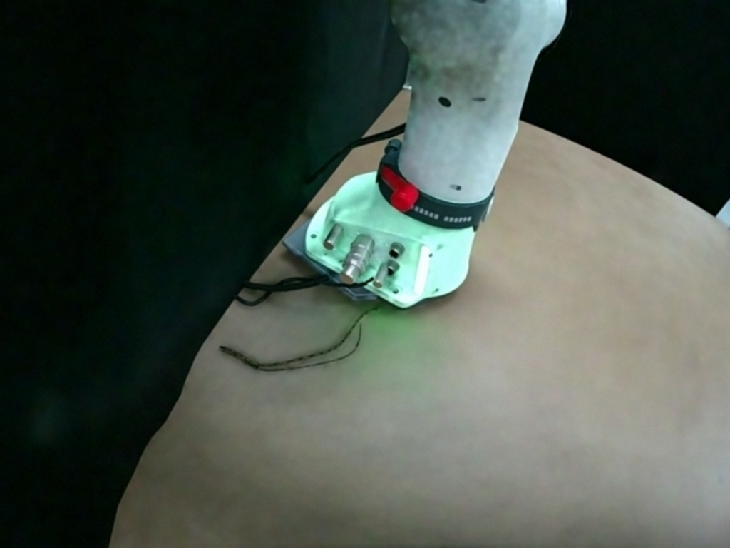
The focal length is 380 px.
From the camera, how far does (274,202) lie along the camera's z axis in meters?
0.464

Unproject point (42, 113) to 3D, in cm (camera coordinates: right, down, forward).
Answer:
(-16.8, -8.3, 13.3)

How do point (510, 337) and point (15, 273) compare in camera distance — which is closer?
point (15, 273)

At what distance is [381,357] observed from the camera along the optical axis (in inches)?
17.15

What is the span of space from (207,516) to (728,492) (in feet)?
2.451

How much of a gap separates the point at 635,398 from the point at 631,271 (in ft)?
0.905

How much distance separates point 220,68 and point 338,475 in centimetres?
39.6

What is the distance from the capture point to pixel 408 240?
408 mm

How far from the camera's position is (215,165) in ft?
1.052

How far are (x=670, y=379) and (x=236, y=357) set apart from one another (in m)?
0.648

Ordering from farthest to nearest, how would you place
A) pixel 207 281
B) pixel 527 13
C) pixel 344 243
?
1. pixel 344 243
2. pixel 207 281
3. pixel 527 13

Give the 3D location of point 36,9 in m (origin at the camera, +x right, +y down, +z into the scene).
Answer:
(-0.159, -0.128, 0.099)

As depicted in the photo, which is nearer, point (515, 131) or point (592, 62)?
point (515, 131)

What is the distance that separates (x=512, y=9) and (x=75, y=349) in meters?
0.357

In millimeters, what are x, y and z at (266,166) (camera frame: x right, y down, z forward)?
(-113, -123, 410)

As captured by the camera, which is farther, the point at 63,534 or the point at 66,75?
the point at 63,534

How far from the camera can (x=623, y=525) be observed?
31.3 cm

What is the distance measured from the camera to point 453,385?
42.2 cm

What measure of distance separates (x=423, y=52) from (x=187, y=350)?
36.6 centimetres

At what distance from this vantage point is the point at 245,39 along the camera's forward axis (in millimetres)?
277

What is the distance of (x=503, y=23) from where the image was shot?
177mm

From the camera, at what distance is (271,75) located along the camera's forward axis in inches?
13.43

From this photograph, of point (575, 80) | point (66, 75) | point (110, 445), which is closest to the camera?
point (66, 75)
